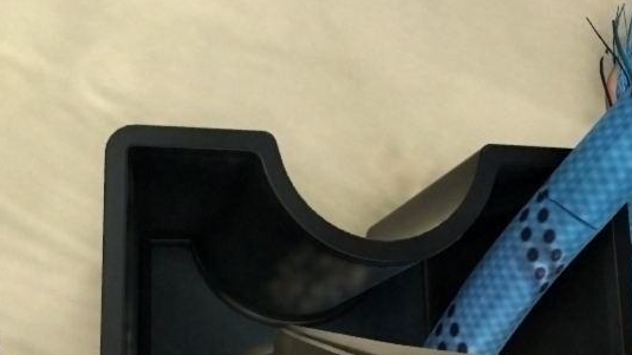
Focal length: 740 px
* **camera range to pixel (x=527, y=251):** 13.7 cm
* **est. distance pixel (x=529, y=39) to pixel (x=229, y=26):** 8.5 cm
* **farthest of pixel (x=161, y=301) and pixel (x=405, y=7):** pixel (x=405, y=7)
* **camera range to pixel (x=209, y=114):** 18.6 cm
* **pixel (x=529, y=39) range from camera:** 22.0 cm
